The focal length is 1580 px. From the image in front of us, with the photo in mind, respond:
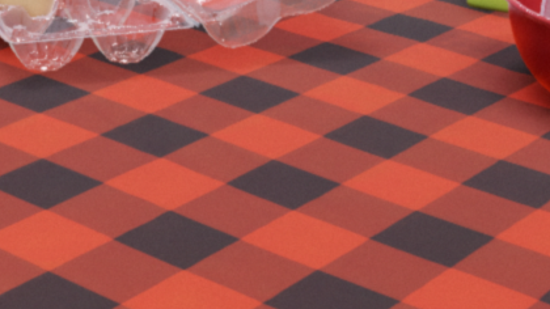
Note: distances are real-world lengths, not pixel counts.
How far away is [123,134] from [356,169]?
0.386 feet

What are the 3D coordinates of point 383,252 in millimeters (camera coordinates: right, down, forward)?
(46, 42, 686)

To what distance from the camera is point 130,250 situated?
670mm

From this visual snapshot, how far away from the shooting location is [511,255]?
69.2cm

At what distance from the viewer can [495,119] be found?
837 millimetres

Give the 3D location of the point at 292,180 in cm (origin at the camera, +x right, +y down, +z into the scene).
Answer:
(0.8, 1.2, 74.8)

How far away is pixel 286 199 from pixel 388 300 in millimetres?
99

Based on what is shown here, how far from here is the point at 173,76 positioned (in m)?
0.863

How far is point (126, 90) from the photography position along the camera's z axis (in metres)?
0.838

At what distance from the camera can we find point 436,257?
685 millimetres

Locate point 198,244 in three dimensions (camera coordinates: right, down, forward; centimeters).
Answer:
(-3.3, 3.9, 68.0)

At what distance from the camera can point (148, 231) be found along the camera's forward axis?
688mm

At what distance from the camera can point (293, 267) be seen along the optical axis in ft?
2.187

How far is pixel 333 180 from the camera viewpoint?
75.2 centimetres
